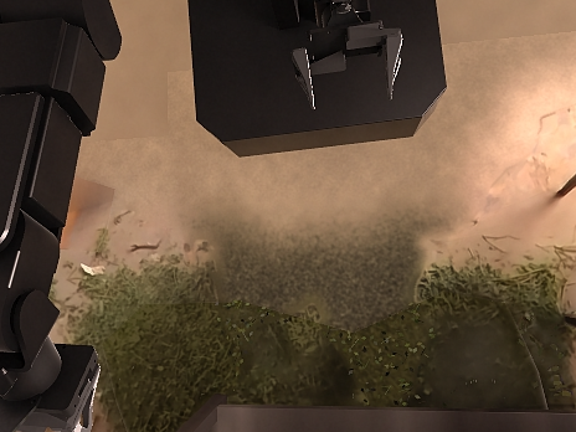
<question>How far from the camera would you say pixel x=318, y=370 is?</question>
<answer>Approximately 1.48m.</answer>
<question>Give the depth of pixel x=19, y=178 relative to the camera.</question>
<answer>Approximately 0.41m.</answer>
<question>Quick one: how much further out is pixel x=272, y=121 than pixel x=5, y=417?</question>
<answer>Approximately 0.87m.</answer>
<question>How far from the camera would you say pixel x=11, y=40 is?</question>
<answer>Approximately 0.47m.</answer>
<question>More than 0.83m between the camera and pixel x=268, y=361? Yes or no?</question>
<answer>Yes.</answer>
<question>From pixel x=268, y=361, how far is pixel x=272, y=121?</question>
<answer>Approximately 0.67m.</answer>
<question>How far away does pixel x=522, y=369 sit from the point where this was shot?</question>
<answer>Approximately 1.38m.</answer>
